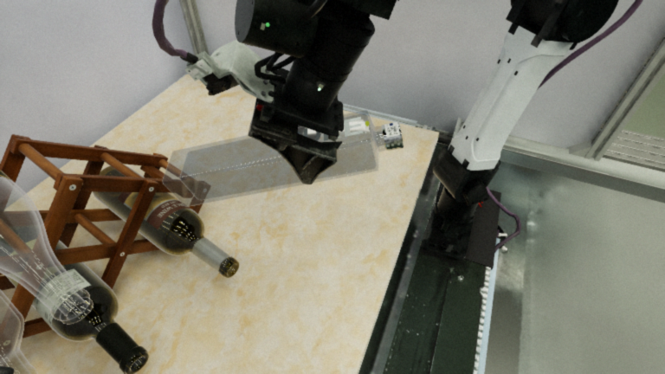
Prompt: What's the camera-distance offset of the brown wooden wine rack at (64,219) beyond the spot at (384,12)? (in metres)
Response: 0.120m

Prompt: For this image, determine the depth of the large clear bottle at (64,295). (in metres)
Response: 0.332m

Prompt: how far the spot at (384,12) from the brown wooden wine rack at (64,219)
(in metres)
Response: 0.422m

